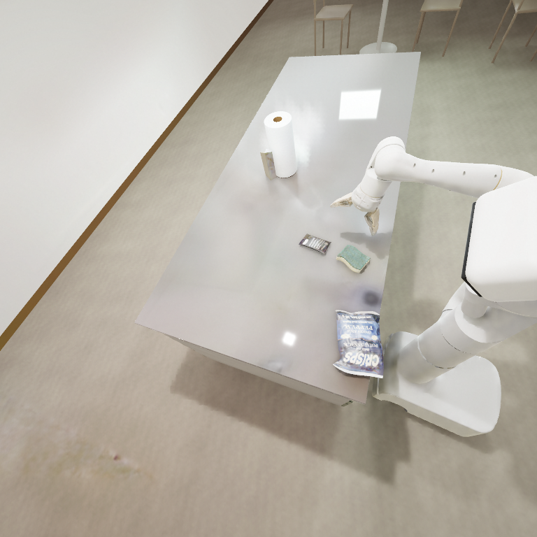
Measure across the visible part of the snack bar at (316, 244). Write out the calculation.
True span ≈ 11.5 cm
Endpoints: (302, 239), (327, 248)
Apparent span = √((327 − 302)² + (248 − 239)²) = 27 px
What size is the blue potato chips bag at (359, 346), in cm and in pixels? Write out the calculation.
True span ≈ 21.1 cm
Endpoints: (358, 374), (361, 311)
Apparent span = √((361 − 358)² + (374 − 311)²) = 63 px
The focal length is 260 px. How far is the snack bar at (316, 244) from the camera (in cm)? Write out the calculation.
Depth = focal length × true span / apparent span = 260 × 11.5 / 27 = 110.7 cm
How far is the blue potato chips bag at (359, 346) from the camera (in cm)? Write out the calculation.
Depth = focal length × true span / apparent span = 260 × 21.1 / 63 = 87.1 cm
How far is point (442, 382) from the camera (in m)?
1.272
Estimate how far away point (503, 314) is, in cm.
63.3
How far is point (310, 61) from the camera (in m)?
1.912
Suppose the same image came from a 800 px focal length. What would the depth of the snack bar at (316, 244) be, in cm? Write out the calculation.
Depth = focal length × true span / apparent span = 800 × 11.5 / 27 = 340.7 cm
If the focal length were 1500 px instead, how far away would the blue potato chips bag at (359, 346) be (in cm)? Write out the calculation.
Depth = focal length × true span / apparent span = 1500 × 21.1 / 63 = 502.4 cm
